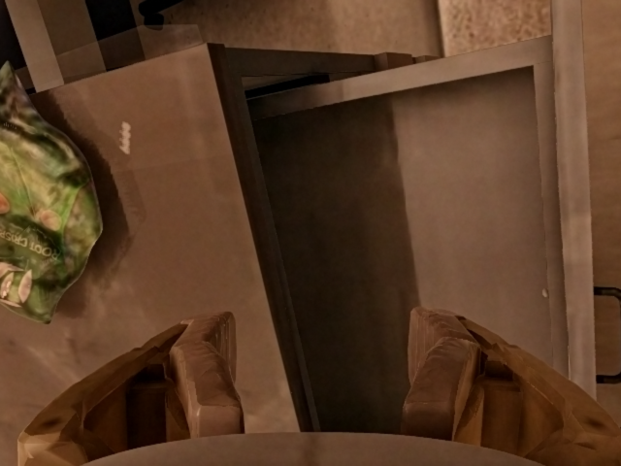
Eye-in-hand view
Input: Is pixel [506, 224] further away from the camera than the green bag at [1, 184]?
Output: Yep.
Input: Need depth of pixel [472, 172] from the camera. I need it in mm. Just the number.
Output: 482
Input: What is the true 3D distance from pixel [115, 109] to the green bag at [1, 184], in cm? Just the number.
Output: 10.5
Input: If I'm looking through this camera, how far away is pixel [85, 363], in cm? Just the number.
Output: 47.2
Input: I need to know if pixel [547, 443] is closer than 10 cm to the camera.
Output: Yep.
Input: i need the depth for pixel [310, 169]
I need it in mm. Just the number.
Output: 563
